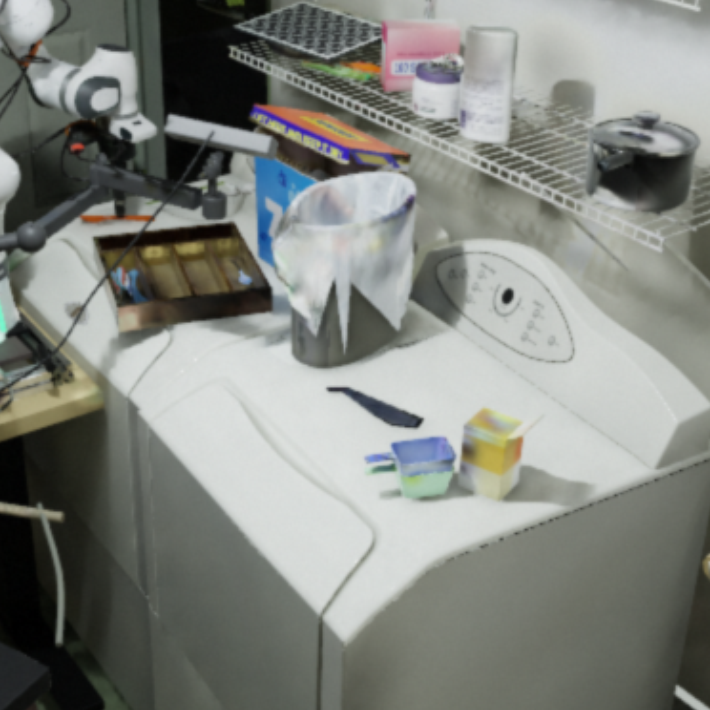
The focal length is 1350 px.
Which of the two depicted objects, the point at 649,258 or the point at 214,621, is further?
the point at 649,258

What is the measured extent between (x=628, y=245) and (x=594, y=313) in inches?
16.51

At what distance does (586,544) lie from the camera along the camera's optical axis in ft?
6.849

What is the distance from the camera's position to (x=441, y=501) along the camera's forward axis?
2.015 m

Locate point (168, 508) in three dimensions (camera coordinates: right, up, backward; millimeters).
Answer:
(-324, -268, -2350)

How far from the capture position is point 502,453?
1.974 metres

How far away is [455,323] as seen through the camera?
2480 mm

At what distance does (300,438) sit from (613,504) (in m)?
0.494

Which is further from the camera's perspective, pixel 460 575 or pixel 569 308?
pixel 569 308

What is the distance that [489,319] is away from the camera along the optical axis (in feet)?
7.925

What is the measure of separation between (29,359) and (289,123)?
0.679 meters

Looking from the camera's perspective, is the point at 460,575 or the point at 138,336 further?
the point at 138,336

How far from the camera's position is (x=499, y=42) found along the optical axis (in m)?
2.360

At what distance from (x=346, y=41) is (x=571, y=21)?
47.0 cm

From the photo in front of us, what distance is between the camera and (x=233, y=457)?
2.184 meters

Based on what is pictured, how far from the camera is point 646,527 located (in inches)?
84.75

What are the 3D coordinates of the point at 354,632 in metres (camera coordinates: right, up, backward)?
(-0.002, -0.385, -1.883)
